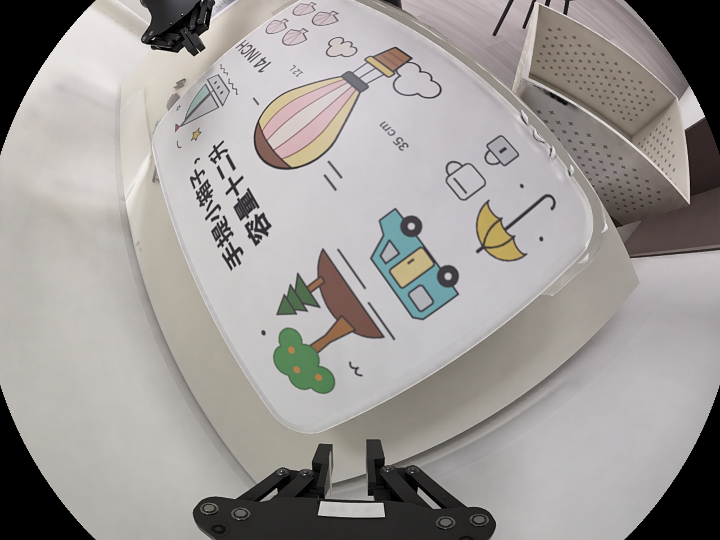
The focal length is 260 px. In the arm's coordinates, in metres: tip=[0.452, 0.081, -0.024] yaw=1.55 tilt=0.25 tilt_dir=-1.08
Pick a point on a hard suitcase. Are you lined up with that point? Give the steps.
Hard suitcase: at (299, 202)
Spot straight below the gripper: (371, 401)
Offset right in the image: about -0.039 m
Offset up in the image: about 0.136 m
Image right, in the arm's axes = (cos(yaw), sin(yaw)) = (cos(1.55), sin(1.55)) = (0.021, 1.000)
Image up, in the arm's axes = (-sin(yaw), cos(yaw)) = (-1.000, 0.021)
Move = offset right * image right + offset up * image up = -0.039 * (0.021, 1.000) + 0.136 * (-1.000, 0.021) = (-0.137, -0.036) m
Goal = tip + move = (0.452, 0.081) + (-0.137, -0.036) = (0.315, 0.045) m
Distance to move = sqrt((-0.137)^2 + (-0.036)^2) = 0.142 m
Lined up (within 0.02 m)? 0.142 >= 0.02, so no
